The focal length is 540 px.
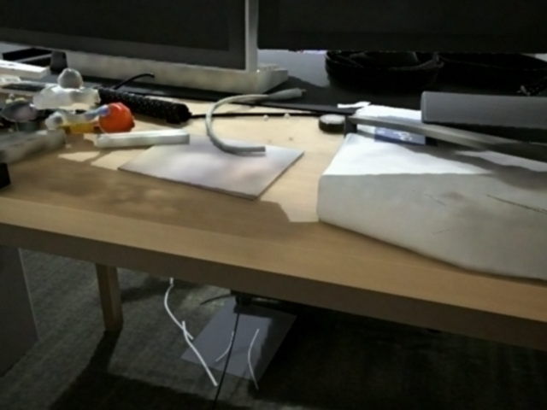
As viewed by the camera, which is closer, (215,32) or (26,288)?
(215,32)

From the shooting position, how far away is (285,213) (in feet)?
1.369

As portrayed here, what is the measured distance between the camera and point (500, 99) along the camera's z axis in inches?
21.64

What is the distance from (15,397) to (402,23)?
1.221 meters

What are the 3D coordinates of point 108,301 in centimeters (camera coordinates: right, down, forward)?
(-43.3, 25.4, 140.7)

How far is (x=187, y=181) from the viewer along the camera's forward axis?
46.5 cm

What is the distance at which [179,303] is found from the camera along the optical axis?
1.568 meters

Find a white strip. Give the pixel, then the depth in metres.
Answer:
[152,136], 0.550 metres

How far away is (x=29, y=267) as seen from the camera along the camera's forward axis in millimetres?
1734

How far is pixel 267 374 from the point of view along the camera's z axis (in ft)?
4.300

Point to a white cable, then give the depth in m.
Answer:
(290,95), 0.714 m

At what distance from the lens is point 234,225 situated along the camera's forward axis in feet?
1.302

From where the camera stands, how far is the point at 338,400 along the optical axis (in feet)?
4.064

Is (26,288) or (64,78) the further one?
(26,288)

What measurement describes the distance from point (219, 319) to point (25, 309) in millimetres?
499

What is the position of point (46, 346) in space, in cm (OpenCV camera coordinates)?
(-58.8, 36.7, 139.4)

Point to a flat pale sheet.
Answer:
(197, 154)

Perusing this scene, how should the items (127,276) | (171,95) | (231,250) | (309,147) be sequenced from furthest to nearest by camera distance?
1. (127,276)
2. (171,95)
3. (309,147)
4. (231,250)

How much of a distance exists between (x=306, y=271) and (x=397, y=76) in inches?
18.10

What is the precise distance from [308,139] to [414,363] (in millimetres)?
958
